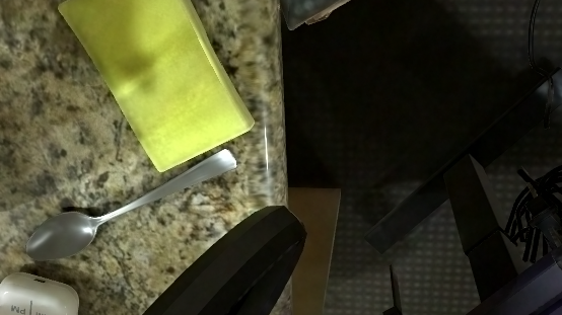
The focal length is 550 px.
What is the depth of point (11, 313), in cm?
41.5
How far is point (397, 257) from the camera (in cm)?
147.4
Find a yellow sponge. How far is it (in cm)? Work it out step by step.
Pixel: (164, 31)
Opposite edges: (110, 90), (208, 38)
Size in pixels = √((208 − 110)² + (90 − 38)²) = 111 px
Physical size ≈ 6.9 cm
Distance from the camera = focal length × physical size ÷ size in pixels = 550 × 6.9 ÷ 111 = 34.2 cm
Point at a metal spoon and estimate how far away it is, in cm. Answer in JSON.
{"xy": [62, 236], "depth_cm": 40.6}
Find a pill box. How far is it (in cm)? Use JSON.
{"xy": [58, 303], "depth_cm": 40.9}
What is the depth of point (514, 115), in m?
1.235
